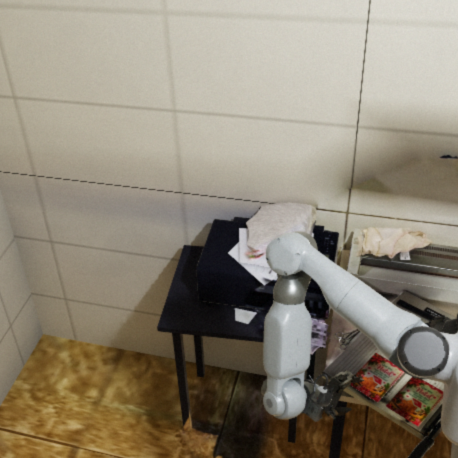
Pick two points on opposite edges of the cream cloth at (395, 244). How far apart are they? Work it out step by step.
Physical span: about 20.7 cm
Opposite edges: (363, 243), (426, 245)
Span in pixels = sqrt((426 - 363)^2 + (245 - 243)^2) = 63 px
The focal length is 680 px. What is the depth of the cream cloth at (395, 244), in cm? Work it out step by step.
Distance = focal length * physical span / span in pixels = 680 * 20.7 / 63 = 223.4 cm
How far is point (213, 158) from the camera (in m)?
2.367
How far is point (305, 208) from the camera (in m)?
2.311
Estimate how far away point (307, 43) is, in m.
2.002
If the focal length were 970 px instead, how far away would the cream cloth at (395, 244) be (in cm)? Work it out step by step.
Distance = focal length * physical span / span in pixels = 970 * 20.7 / 63 = 318.7 cm
